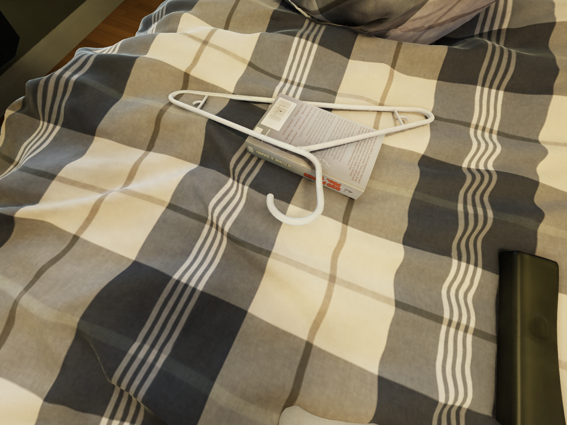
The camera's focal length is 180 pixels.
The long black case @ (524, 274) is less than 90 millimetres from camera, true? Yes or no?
no
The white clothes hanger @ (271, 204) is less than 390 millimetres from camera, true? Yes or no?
yes
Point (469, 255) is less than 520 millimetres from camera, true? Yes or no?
yes
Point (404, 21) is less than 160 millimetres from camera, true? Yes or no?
no
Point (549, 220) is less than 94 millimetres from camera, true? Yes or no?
no
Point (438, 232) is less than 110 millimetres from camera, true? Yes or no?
no
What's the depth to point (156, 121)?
266 millimetres
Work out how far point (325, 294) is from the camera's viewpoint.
199 millimetres
